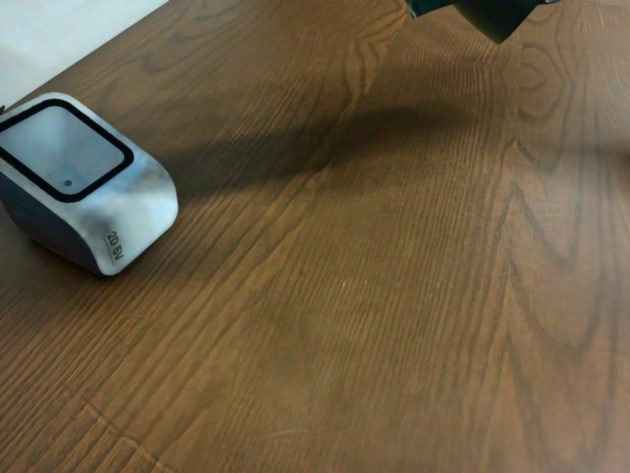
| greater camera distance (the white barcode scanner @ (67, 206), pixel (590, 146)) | Pixel (590, 146) |
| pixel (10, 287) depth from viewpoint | 0.380 metres |
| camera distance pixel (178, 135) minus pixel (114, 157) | 0.131 metres |
